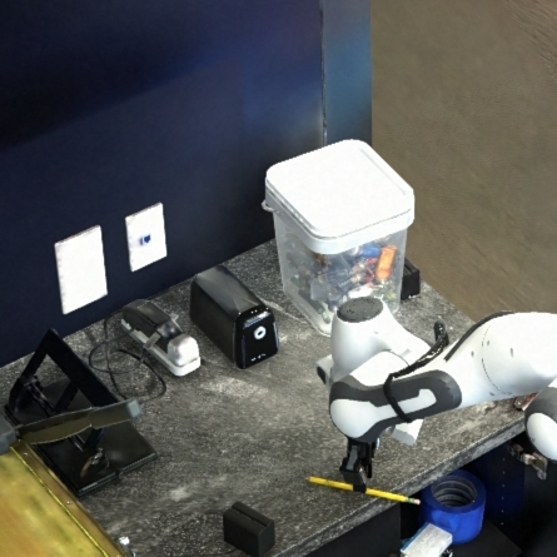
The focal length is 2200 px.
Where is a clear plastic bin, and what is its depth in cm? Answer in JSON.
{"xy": [334, 269], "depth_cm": 357.2}
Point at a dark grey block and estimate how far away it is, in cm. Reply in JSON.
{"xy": [240, 522], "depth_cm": 326.1}
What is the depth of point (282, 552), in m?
3.295
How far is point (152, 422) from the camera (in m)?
3.506
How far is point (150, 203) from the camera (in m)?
3.637
